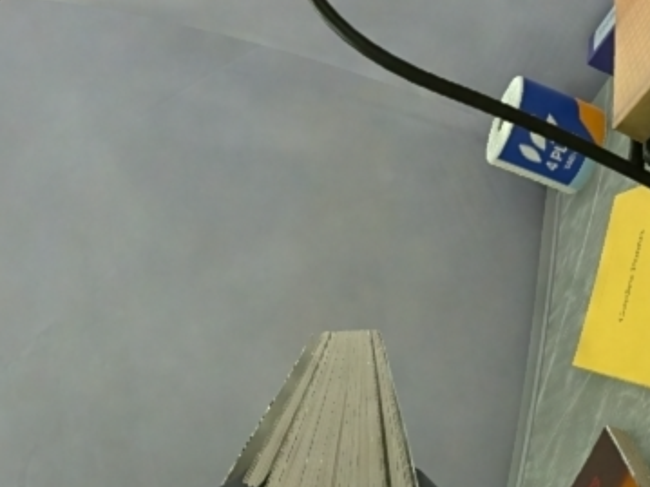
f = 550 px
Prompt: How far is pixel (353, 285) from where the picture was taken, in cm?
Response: Its depth is about 57.7 cm.

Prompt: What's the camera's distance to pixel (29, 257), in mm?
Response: About 545 mm from the camera.

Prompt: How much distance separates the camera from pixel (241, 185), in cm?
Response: Pixel (241, 185) sits about 61.5 cm away.

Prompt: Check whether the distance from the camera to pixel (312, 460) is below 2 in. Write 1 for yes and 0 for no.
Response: 0

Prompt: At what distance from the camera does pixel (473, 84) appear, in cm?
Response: Depth: 66.7 cm.

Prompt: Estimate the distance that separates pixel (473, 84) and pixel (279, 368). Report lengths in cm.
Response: ~42.4 cm

